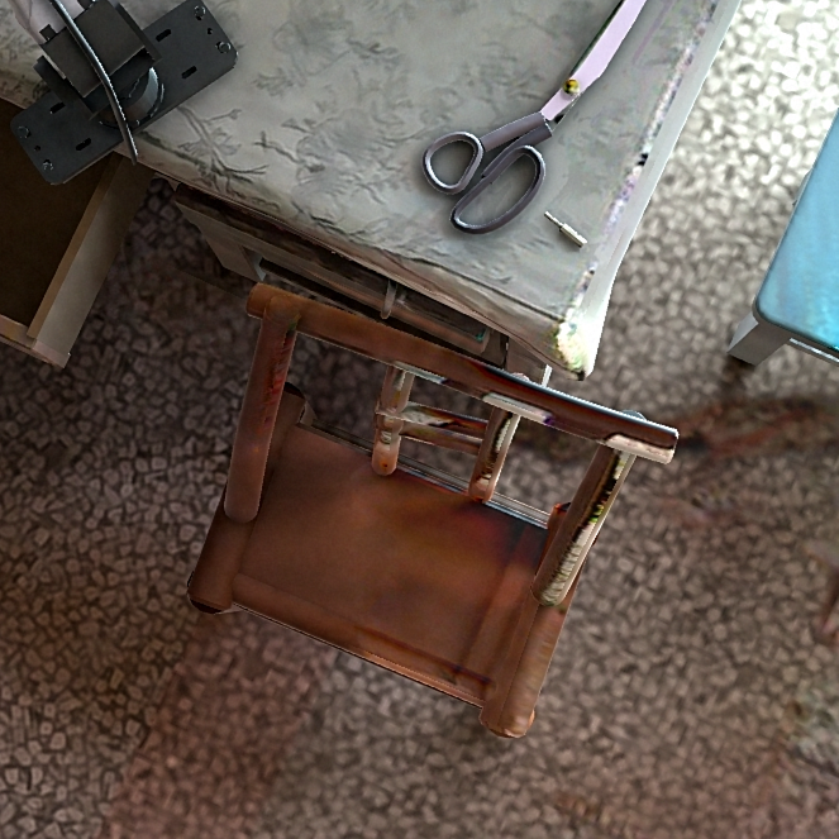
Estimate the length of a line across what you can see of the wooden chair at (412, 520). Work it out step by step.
Physical size ≈ 37.2 cm
Edge pixels: (231, 457), (579, 578)
Size in pixels = sqrt((579 - 231)^2 + (578 - 457)^2) = 368 px
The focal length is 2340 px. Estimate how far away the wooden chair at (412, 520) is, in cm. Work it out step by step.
Distance from the camera = focal length * physical size / size in pixels = 2340 * 37.2 / 368 = 236.5 cm
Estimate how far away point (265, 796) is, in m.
2.838
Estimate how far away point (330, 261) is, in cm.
212.8
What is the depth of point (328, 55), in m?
2.045
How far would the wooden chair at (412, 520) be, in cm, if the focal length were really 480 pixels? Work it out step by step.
Distance from the camera = focal length * physical size / size in pixels = 480 * 37.2 / 368 = 48.5 cm
